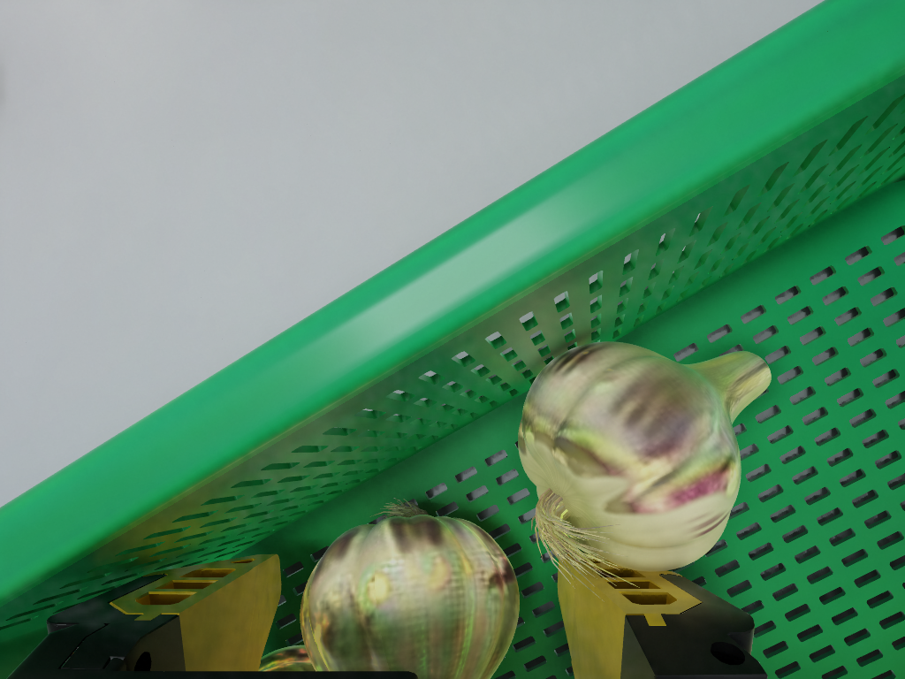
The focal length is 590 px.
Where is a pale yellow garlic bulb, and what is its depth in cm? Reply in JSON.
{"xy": [422, 603], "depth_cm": 14.6}
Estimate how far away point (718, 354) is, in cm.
19.0
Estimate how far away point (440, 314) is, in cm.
9.6
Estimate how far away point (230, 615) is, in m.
0.145
